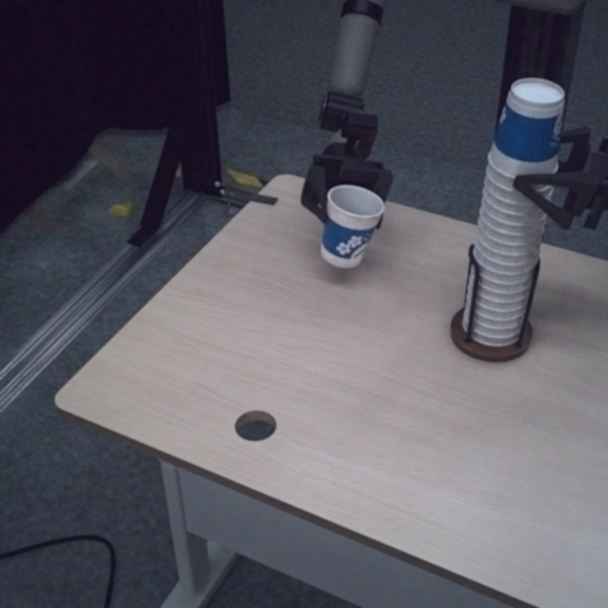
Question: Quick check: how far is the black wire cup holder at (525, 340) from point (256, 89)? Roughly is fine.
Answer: 7 feet

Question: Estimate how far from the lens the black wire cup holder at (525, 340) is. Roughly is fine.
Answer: 4 feet

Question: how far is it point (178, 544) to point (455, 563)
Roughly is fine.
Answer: 2 feet

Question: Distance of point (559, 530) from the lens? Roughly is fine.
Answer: 3 feet

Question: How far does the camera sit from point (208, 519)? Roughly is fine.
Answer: 5 feet

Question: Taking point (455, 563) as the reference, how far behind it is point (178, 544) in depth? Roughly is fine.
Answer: 2 feet

